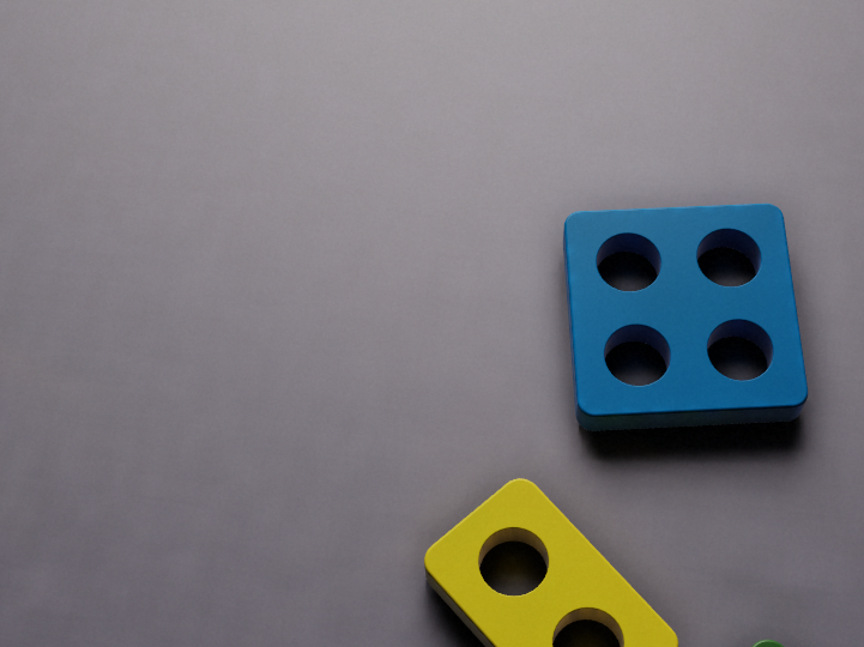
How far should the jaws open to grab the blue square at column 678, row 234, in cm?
4.5

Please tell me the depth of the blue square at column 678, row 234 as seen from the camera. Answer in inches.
13.5

